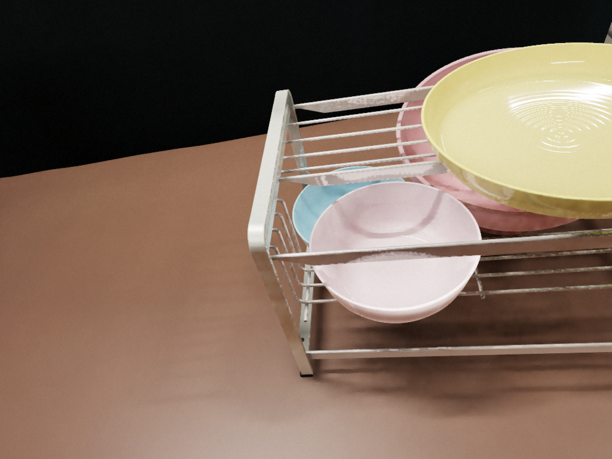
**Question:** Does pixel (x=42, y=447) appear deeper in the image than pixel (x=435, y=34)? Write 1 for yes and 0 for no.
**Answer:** 0

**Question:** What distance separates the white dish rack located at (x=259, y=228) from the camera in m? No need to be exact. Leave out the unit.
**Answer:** 0.25

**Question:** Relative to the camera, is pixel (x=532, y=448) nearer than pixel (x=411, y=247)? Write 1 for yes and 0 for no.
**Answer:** 0

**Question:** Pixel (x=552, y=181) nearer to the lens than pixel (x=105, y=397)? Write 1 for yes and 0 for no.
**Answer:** 1

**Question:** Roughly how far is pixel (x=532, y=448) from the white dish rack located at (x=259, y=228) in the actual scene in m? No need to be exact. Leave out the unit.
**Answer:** 0.26

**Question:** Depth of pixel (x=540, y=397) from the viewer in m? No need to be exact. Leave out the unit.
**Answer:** 0.34

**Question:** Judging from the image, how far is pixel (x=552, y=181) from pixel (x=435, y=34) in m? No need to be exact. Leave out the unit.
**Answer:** 0.39

